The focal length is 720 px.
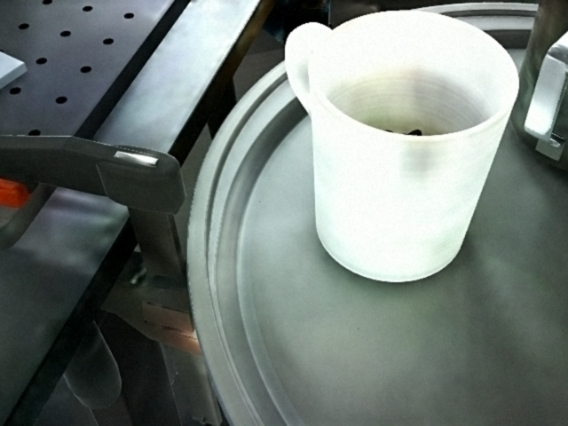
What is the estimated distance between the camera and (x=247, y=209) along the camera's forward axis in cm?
32.1

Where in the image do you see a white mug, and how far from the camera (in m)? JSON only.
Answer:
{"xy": [401, 59], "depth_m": 0.288}

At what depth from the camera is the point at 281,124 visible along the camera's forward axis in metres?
0.35

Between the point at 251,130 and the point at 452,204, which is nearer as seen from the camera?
the point at 452,204

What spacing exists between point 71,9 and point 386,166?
24.7 cm

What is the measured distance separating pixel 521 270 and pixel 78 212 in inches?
7.53

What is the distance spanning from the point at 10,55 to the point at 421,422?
0.903 feet

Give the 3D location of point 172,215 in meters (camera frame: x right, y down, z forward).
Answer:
(-0.046, 0.001, 0.301)

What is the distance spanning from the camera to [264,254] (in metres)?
0.30

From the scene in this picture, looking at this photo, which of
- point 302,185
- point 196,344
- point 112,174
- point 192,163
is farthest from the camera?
point 192,163

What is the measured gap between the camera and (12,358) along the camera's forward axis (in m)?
0.27

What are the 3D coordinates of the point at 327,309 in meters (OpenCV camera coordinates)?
(0.017, 0.038, 0.284)

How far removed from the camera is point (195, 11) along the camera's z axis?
16.73 inches

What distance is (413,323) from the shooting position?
0.916ft

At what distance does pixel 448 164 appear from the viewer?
0.777ft

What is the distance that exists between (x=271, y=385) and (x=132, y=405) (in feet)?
1.60

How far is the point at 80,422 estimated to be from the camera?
1067 millimetres

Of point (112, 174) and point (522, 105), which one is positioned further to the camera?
point (522, 105)
